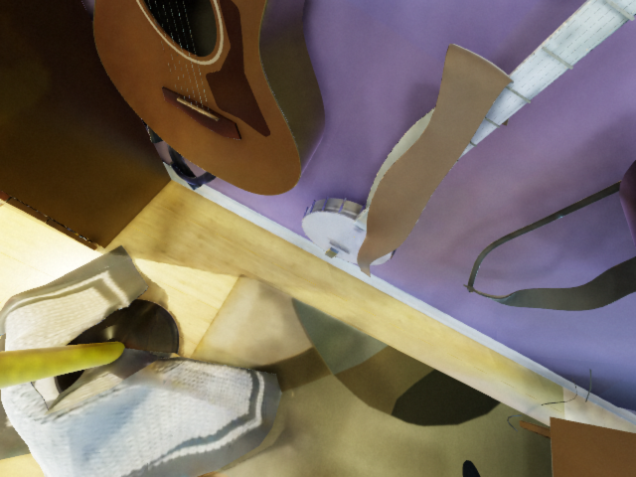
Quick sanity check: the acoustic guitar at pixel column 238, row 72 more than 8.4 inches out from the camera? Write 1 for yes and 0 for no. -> 1
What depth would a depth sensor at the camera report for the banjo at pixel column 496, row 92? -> It's 9.5 inches away.
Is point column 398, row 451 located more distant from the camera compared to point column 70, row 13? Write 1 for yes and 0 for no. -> 1
